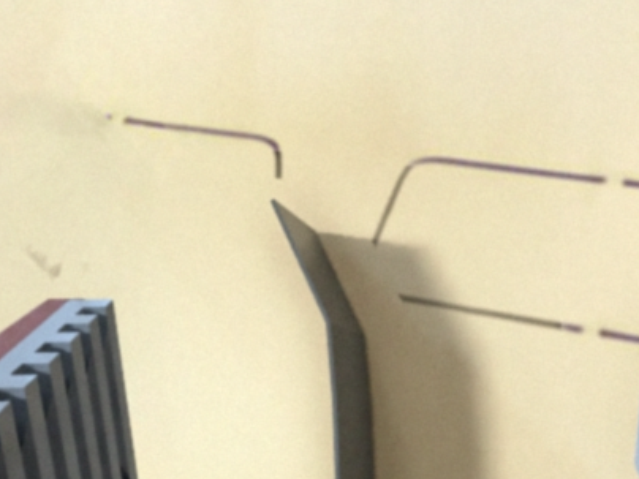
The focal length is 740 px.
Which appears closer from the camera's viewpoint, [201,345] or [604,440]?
[604,440]

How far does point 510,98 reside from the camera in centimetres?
15.2

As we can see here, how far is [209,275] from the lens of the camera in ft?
0.54

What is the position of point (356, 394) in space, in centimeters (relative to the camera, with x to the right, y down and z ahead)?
(0.7, 2.9, 13.7)

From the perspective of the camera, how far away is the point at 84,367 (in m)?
0.06

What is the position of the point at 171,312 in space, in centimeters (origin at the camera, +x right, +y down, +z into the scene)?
(-3.2, 1.6, 16.4)

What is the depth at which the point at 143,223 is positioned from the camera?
0.562 feet

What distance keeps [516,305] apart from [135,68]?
0.10 meters

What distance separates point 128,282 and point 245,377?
3.6 cm

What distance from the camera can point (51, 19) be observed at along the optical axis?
19.2cm

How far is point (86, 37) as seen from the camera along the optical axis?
18.8 cm

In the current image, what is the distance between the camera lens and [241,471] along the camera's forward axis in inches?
5.95

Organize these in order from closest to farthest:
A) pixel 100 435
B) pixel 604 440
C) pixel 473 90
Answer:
pixel 100 435
pixel 604 440
pixel 473 90

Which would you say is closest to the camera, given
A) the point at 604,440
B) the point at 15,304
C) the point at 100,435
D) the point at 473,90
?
the point at 100,435

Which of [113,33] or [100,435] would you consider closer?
[100,435]

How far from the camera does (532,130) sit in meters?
0.15

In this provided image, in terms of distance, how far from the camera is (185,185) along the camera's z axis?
0.558ft

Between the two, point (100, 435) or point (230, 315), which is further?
point (230, 315)

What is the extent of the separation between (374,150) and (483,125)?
23 millimetres

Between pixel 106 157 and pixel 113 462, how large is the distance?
0.12 metres

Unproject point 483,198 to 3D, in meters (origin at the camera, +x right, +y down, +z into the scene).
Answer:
(0.033, -0.008, 0.149)

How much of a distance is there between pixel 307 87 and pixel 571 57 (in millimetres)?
56

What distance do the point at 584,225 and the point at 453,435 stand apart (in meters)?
0.05
